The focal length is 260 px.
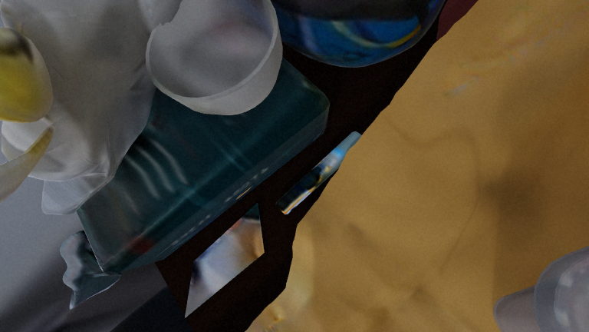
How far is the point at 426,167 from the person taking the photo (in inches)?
9.72

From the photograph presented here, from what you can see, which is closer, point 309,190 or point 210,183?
point 210,183

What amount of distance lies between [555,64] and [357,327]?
279mm

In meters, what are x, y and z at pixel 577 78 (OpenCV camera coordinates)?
(0.242, -0.075, 0.226)

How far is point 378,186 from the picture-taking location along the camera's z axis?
25.4 cm

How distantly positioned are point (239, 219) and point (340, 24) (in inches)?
8.50

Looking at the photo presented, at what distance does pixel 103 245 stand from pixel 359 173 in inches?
9.53

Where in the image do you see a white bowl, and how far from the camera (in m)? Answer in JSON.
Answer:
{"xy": [212, 44], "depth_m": 0.229}

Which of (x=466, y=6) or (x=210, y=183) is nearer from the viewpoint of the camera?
(x=210, y=183)

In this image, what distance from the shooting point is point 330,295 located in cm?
23.7

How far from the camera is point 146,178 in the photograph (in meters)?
0.243

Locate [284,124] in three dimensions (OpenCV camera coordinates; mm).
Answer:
(-9, -36, 231)

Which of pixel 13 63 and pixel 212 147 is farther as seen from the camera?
pixel 212 147

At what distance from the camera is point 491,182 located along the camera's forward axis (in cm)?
23.5

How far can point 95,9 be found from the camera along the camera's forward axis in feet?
0.563

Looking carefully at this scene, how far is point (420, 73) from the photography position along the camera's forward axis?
0.793 feet

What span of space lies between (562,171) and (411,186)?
0.448ft

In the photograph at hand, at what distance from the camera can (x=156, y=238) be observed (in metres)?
0.234
